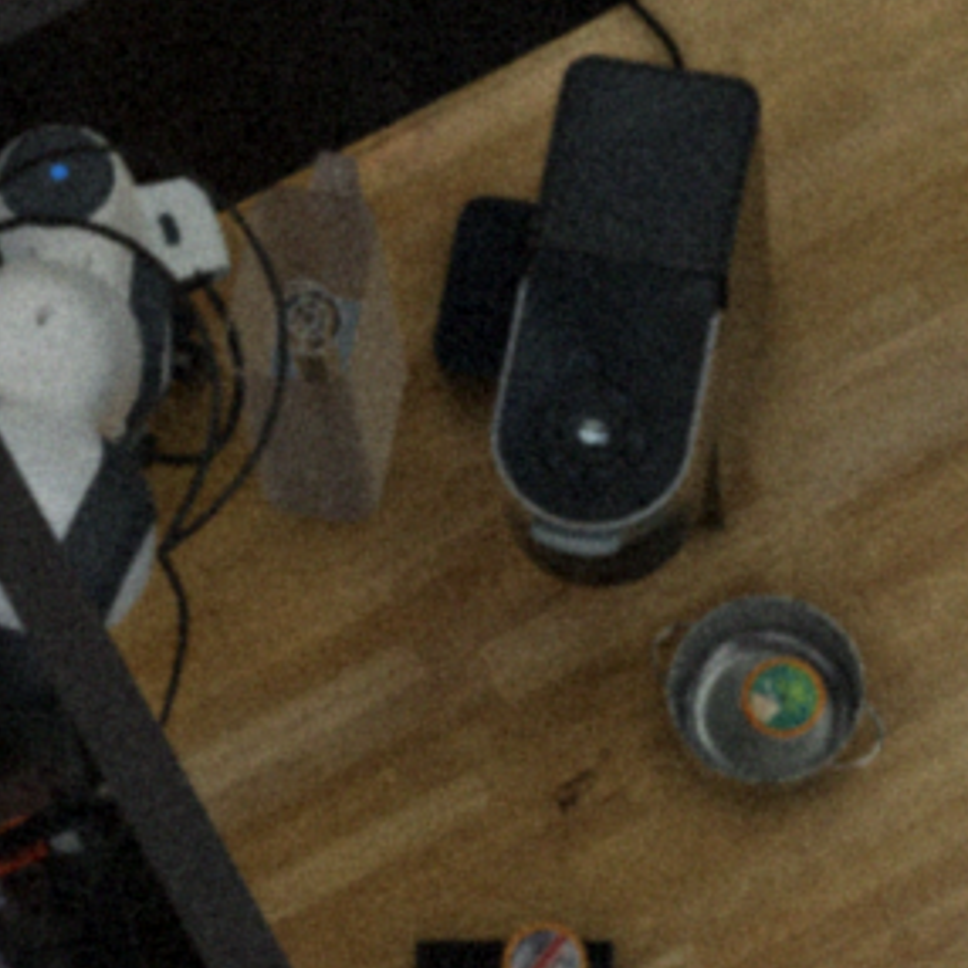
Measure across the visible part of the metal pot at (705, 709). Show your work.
Actual span ≈ 12.6 cm
Edge pixels: (730, 602), (807, 791)
Apparent span = sqrt((807 - 730)^2 + (791 - 602)^2) = 204 px
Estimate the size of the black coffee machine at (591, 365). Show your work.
Actual span ≈ 30.9 cm
Edge pixels: (551, 575), (650, 64)
Apparent span = sqrt((650 - 551)^2 + (575 - 64)^2) = 521 px
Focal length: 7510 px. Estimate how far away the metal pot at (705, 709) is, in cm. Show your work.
Distance from the camera = focal length * actual span / apparent span = 7510 * 12.6 / 204 = 463.9 cm
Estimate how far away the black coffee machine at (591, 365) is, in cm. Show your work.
Distance from the camera = focal length * actual span / apparent span = 7510 * 30.9 / 521 = 445.4 cm
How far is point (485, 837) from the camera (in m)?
4.632
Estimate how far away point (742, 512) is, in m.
4.697
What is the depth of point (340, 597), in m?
4.684
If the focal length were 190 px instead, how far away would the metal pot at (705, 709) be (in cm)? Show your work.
Distance from the camera = focal length * actual span / apparent span = 190 * 12.6 / 204 = 11.7 cm
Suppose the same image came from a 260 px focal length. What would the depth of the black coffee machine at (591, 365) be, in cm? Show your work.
Distance from the camera = focal length * actual span / apparent span = 260 * 30.9 / 521 = 15.4 cm
